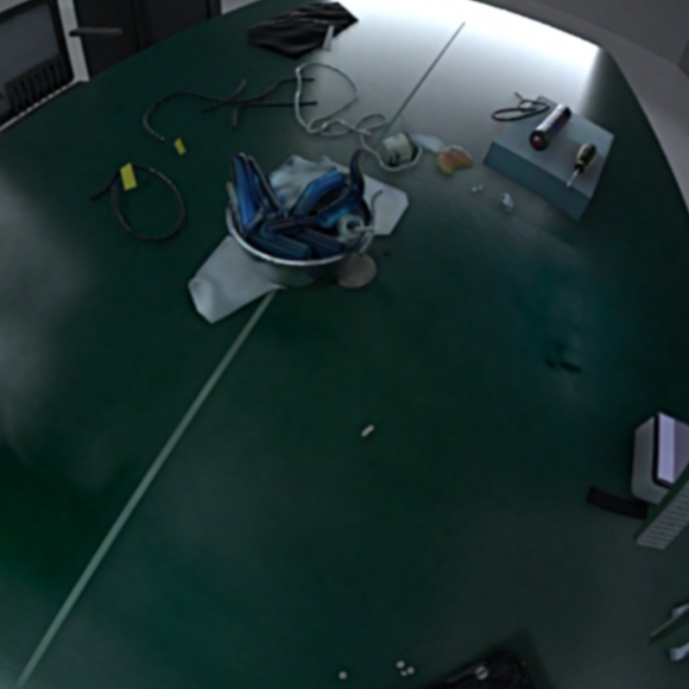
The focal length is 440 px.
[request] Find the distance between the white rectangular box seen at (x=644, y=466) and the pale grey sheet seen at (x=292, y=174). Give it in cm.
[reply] roughly 45.5 centimeters
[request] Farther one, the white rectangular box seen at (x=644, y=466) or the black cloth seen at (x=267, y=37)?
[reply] the black cloth
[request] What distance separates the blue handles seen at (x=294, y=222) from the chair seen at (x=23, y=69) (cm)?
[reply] roughly 146.7 centimeters
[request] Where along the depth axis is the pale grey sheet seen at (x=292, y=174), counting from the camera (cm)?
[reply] roughly 42.5 centimeters
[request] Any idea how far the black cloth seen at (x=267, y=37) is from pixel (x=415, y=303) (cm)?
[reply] roughly 79.9 centimeters
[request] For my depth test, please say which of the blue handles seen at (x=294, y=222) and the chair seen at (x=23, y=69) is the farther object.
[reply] the chair
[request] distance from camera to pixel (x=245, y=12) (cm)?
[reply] roughly 96.2 centimeters
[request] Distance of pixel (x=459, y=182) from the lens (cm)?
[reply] roughly 56.4 centimeters
